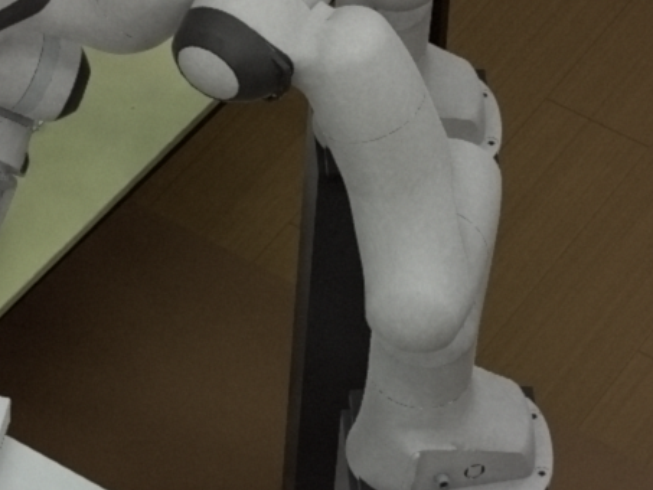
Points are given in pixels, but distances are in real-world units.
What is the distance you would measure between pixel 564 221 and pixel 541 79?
300mm

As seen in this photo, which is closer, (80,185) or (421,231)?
(421,231)

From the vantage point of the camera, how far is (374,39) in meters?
3.105

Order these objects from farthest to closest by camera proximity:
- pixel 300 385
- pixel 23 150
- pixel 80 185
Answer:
pixel 300 385, pixel 80 185, pixel 23 150

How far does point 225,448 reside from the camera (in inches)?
179.27

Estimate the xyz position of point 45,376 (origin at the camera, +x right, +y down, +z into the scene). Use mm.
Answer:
(-398, 187, 4624)

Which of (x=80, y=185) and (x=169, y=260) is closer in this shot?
(x=80, y=185)

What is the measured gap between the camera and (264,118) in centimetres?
499.5

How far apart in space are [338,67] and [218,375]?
1.591 m

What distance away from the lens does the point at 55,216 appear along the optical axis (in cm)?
385.9

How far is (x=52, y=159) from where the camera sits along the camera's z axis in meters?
3.923

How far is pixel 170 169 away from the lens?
491.2cm

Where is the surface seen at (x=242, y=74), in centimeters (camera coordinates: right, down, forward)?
(-7.9, -16.1, 308.4)

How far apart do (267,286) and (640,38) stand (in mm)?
803

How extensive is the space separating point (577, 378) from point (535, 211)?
0.328 m

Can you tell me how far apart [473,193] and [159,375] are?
1.417 meters

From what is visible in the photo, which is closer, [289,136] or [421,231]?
[421,231]

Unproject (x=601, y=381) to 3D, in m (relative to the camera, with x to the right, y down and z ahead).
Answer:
(0.393, 0.195, 4.675)

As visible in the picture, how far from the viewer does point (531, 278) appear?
480.1 cm

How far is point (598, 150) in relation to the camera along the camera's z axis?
4987 mm

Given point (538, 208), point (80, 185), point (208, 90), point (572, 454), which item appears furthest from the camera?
point (538, 208)

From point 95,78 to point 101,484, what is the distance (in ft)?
2.355

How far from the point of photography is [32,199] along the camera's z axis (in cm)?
387.5
